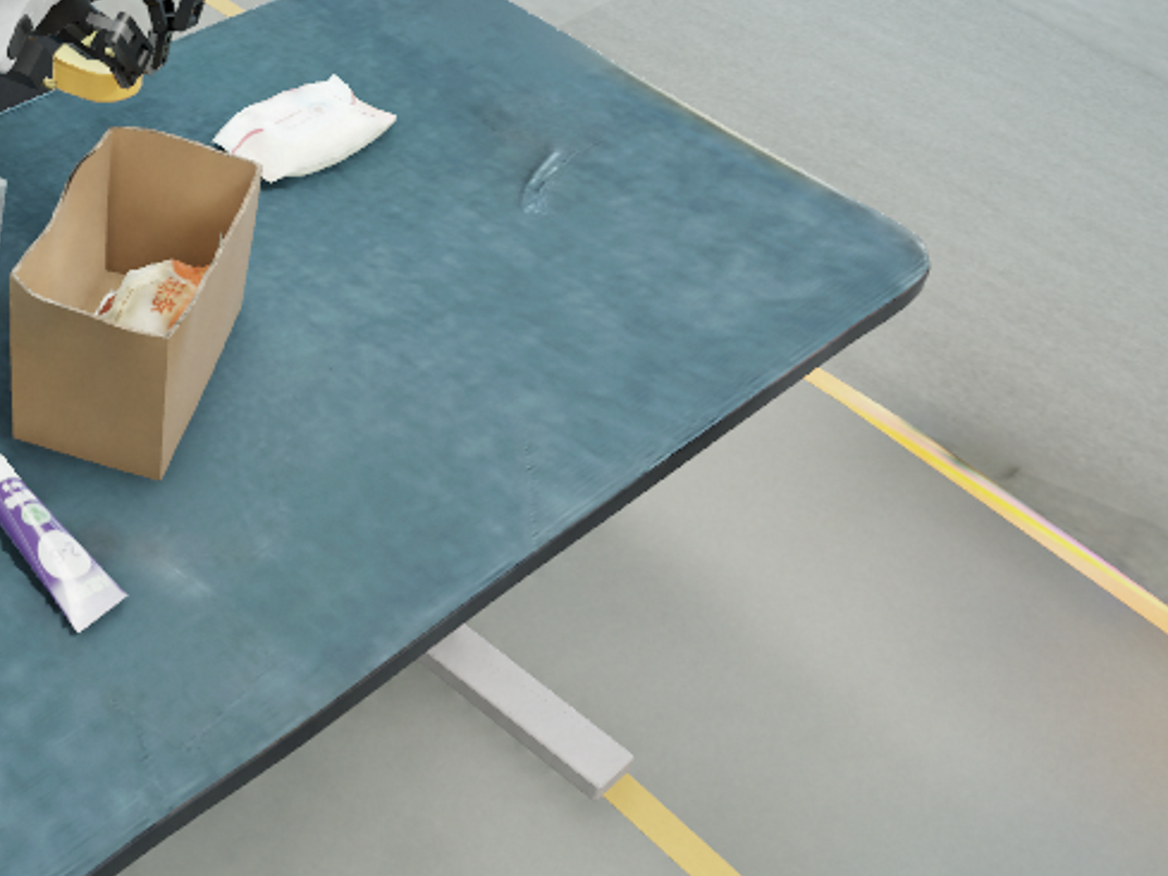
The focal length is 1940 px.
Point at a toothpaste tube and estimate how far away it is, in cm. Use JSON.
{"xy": [77, 600], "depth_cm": 140.7}
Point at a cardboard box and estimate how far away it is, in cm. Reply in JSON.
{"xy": [132, 180], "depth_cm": 163.4}
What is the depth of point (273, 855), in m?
2.154
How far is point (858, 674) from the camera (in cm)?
244.9
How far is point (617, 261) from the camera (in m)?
1.802
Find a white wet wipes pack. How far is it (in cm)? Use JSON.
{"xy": [309, 115], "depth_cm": 187.9}
